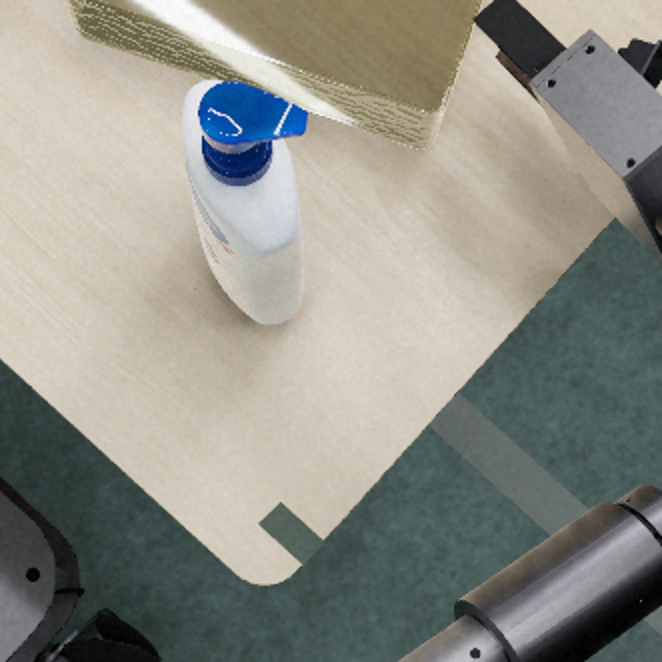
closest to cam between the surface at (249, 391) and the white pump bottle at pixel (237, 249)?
white pump bottle at pixel (237, 249)

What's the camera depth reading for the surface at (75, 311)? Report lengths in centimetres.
92.3

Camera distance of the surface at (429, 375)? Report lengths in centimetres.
92.0

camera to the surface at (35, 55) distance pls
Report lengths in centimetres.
95.8

